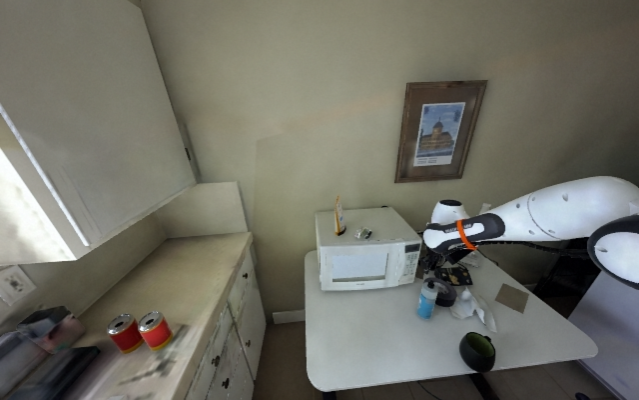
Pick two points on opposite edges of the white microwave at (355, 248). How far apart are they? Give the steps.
True size ≈ 53.0 cm
Edges: (317, 252), (421, 243)
Apparent size = √((421 - 317)² + (252 - 243)²) = 104 px
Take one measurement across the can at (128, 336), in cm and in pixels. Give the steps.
True size ≈ 12.5 cm
Edges: (115, 318), (137, 347)
Apparent size = √((137 - 115)² + (347 - 318)²) = 36 px
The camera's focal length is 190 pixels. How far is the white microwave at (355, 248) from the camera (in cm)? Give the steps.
Depth = focal length × true size / apparent size = 190 × 53.0 / 104 = 96.8 cm
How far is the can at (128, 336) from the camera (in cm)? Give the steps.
Depth = focal length × true size / apparent size = 190 × 12.5 / 36 = 66.0 cm
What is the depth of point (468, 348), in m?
0.708
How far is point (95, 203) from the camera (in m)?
0.595
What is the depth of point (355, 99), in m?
1.058
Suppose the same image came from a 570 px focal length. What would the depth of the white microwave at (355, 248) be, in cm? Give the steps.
Depth = focal length × true size / apparent size = 570 × 53.0 / 104 = 290.5 cm
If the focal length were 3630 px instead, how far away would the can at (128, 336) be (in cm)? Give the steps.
Depth = focal length × true size / apparent size = 3630 × 12.5 / 36 = 1260.4 cm
